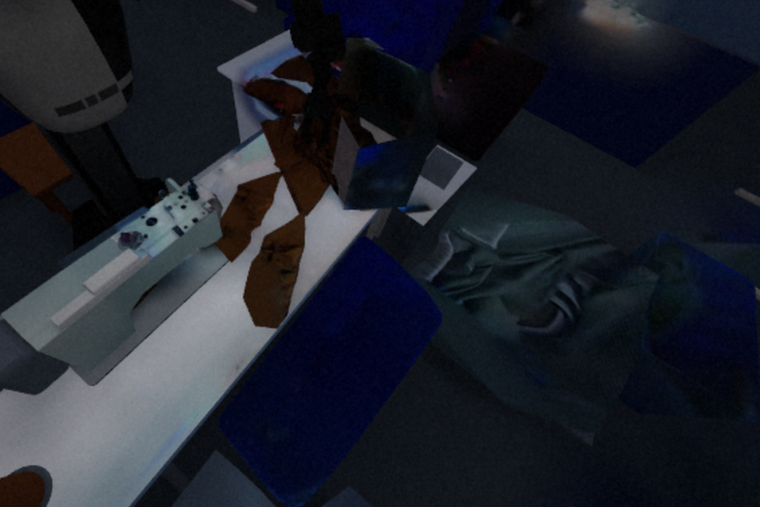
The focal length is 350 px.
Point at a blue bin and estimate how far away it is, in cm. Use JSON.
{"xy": [361, 299], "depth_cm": 106.9}
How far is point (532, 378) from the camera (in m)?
1.26
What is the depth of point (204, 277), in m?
0.94
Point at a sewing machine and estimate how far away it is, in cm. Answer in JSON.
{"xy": [36, 361], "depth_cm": 61.9}
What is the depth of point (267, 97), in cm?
127.8
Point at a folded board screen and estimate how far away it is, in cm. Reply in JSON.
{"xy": [412, 120], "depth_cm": 122.4}
